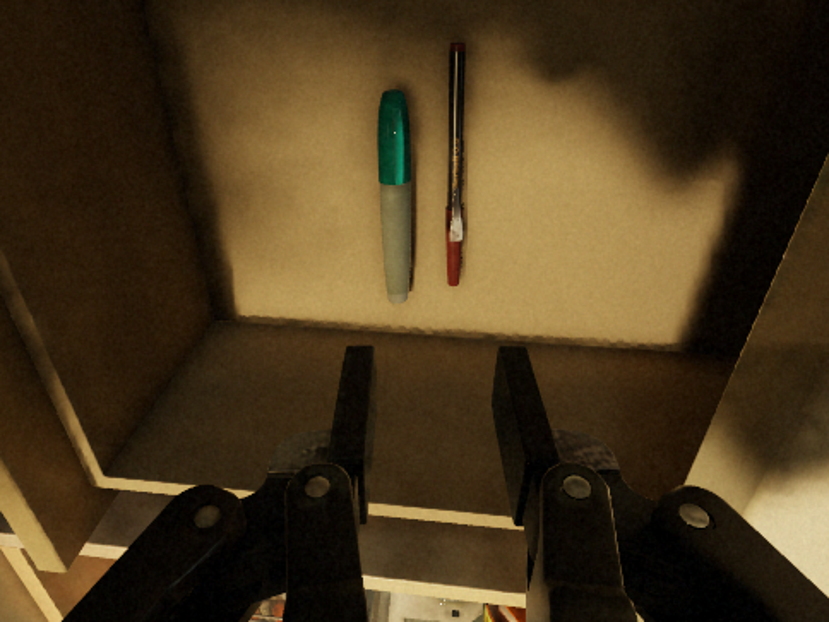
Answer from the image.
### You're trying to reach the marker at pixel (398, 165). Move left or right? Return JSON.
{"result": "left"}

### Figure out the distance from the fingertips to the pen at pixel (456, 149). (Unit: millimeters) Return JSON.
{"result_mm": 203}

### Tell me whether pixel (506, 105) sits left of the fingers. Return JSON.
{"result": false}

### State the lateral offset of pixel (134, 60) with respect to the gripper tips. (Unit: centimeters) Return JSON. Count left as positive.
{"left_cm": 15.6}

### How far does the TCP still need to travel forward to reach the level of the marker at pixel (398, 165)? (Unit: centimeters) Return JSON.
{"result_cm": 19.6}

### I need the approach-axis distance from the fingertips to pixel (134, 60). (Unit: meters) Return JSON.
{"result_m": 0.212}

